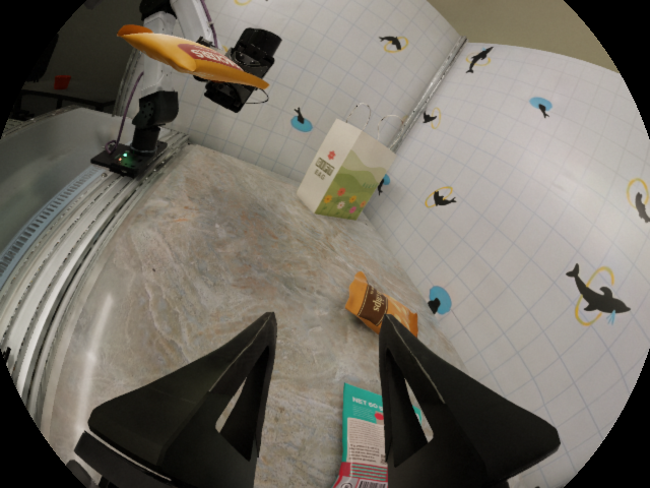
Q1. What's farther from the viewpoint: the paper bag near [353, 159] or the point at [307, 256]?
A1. paper bag near [353, 159]

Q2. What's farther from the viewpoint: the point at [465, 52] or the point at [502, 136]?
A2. point at [465, 52]

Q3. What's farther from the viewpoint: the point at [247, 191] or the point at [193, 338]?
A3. point at [247, 191]

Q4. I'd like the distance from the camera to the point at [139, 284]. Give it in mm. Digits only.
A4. 218

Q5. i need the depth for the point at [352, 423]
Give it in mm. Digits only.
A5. 210

